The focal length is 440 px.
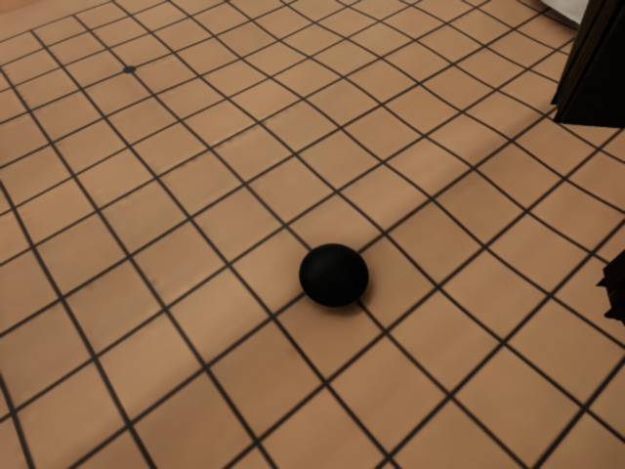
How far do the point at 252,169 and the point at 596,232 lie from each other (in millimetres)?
118

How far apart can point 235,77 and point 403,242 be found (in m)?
0.11

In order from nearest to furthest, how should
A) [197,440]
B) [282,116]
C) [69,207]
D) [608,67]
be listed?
[608,67] → [197,440] → [69,207] → [282,116]

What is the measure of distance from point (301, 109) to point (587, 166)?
11.0 centimetres

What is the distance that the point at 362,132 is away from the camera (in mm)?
171

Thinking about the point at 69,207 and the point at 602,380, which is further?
the point at 69,207

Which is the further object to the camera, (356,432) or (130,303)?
(130,303)

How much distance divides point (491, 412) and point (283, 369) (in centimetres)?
5.4

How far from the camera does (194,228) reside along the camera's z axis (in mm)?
146

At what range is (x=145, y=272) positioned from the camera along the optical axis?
0.454 ft

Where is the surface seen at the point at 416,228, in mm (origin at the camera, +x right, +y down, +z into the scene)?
(34, -2, 144)

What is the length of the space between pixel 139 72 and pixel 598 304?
0.656 ft

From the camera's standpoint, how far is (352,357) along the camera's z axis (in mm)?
122

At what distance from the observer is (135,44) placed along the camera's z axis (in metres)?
0.21

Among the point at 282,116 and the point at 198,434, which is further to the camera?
the point at 282,116

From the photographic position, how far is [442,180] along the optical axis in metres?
0.16

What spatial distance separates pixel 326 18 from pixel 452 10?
0.06 m

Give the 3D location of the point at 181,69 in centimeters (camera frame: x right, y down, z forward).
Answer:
(-6.0, -7.6, 20.2)

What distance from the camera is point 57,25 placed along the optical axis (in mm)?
228

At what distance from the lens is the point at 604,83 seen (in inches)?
2.86

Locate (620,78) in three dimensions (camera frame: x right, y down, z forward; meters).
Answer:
(0.050, -0.025, 0.072)

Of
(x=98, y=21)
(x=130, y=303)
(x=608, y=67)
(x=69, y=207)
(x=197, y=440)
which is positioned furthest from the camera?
(x=98, y=21)

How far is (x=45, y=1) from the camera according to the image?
250mm
